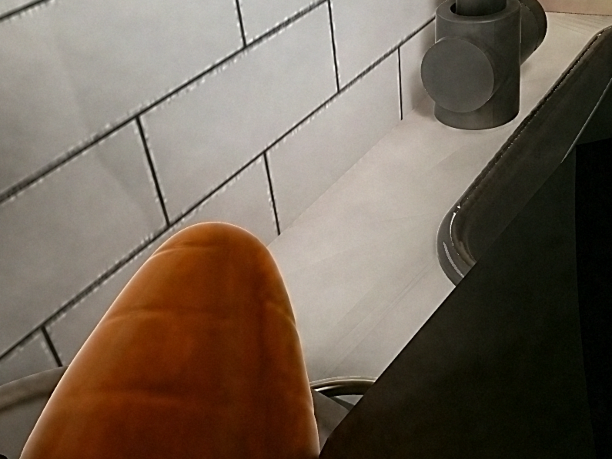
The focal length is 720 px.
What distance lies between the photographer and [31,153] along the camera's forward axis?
17.0 centimetres

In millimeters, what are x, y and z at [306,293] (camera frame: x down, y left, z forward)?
(21, 0, 239)

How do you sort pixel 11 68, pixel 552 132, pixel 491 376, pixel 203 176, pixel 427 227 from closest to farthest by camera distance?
pixel 491 376, pixel 11 68, pixel 203 176, pixel 427 227, pixel 552 132

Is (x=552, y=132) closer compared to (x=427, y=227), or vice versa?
(x=427, y=227)

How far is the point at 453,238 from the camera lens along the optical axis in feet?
0.797

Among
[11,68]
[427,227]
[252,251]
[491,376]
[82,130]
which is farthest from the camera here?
[427,227]

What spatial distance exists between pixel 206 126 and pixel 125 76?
3.7cm

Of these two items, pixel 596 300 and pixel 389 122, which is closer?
pixel 596 300

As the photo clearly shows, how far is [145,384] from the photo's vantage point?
0.071 meters

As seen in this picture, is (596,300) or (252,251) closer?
(596,300)

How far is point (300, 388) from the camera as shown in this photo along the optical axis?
81 millimetres

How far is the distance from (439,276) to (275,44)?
9.5cm

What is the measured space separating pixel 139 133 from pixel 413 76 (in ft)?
0.555

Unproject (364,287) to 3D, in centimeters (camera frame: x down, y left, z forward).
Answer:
(1.9, -1.9, 23.7)

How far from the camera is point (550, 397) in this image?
0.060ft

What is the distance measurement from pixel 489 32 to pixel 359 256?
0.361 feet

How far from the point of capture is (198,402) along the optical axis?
7.1 cm

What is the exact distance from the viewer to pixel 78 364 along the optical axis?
0.256ft

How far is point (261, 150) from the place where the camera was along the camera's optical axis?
24.7cm

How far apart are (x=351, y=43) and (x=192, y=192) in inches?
3.88

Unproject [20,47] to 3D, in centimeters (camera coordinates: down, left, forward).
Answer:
(-4.2, 6.5, 16.2)

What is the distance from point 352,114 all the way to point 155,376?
9.12 inches

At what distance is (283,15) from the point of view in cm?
24.0
